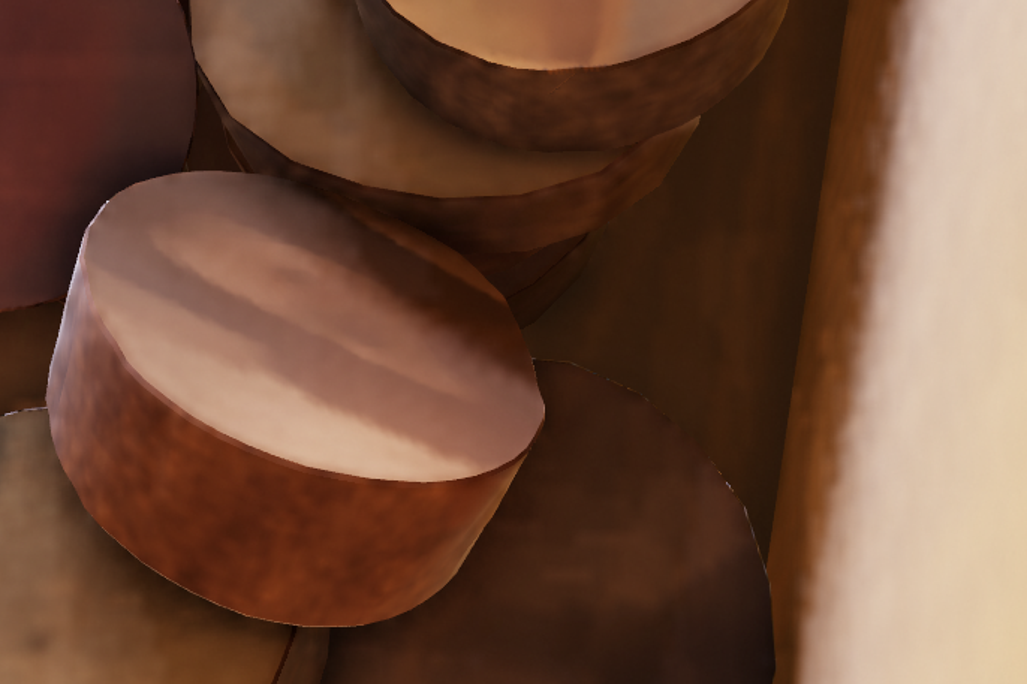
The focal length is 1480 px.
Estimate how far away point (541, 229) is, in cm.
17.7
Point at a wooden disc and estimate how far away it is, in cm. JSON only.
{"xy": [247, 310], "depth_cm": 14.6}
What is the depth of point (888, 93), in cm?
16.7
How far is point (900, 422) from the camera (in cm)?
11.7
